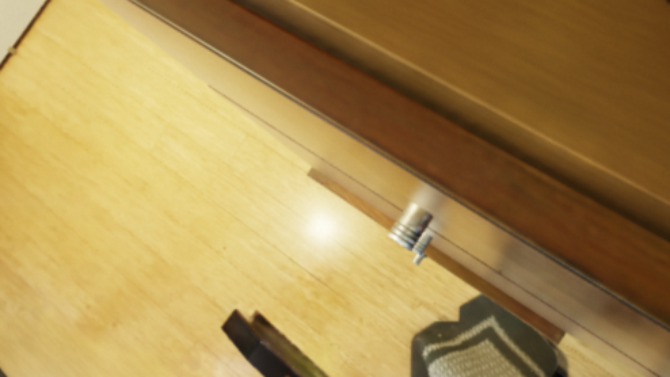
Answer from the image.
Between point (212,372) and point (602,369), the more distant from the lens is point (212,372).
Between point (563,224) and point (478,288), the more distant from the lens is point (478,288).
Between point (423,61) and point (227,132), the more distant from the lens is point (227,132).
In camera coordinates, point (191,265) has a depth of 132.8 centimetres.
